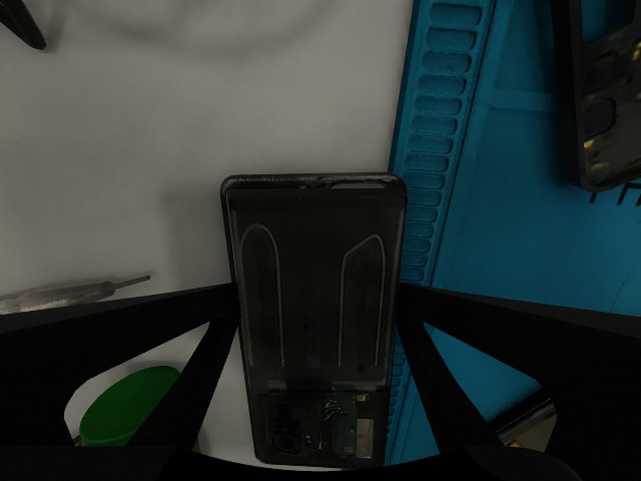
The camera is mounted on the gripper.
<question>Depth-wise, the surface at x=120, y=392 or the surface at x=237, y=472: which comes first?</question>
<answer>The surface at x=237, y=472</answer>
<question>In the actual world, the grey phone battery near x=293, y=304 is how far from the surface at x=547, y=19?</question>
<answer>Roughly 12.8 cm</answer>
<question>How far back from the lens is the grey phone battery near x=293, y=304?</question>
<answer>Roughly 8.9 cm</answer>
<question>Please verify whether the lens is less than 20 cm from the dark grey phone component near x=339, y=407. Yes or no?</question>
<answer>Yes</answer>
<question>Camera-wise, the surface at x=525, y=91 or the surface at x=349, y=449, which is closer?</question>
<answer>The surface at x=525, y=91</answer>
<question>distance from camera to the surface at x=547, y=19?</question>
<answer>Roughly 7.3 cm</answer>
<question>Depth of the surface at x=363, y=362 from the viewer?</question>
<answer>Roughly 9.6 cm</answer>
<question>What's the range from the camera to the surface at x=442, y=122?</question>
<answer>Roughly 8.0 cm</answer>
